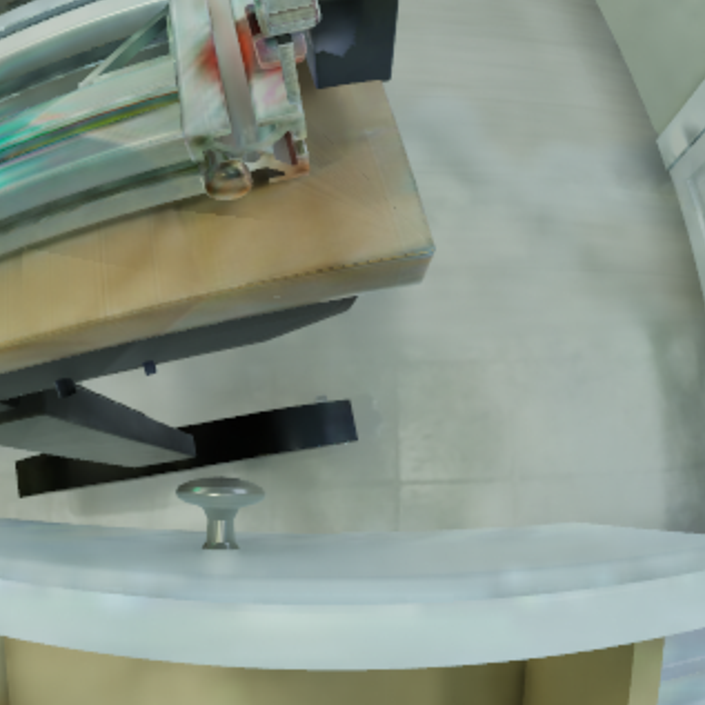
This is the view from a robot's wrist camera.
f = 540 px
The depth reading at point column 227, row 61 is 173 mm.
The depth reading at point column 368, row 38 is 178 mm.
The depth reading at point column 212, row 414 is 971 mm.
